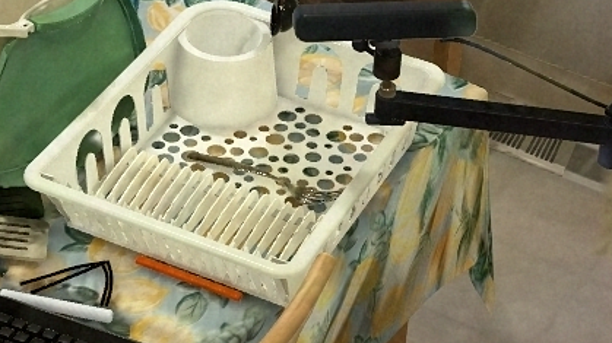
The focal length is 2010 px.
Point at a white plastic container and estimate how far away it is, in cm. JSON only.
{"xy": [227, 95], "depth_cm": 250.6}
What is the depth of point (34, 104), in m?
2.421
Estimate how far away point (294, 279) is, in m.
2.212
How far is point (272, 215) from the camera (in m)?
2.365
